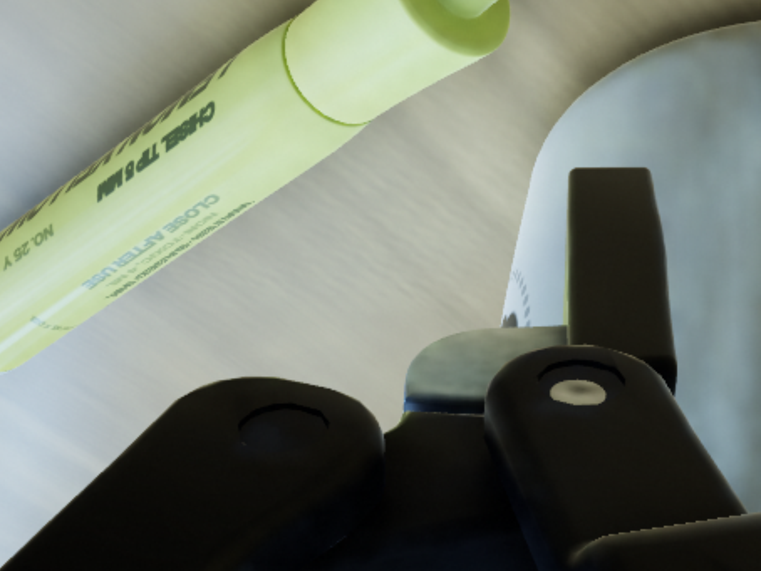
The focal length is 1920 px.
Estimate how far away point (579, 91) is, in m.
0.259
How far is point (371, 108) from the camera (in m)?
0.234
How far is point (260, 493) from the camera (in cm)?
11.0
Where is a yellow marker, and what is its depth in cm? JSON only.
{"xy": [264, 119], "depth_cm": 23.8}
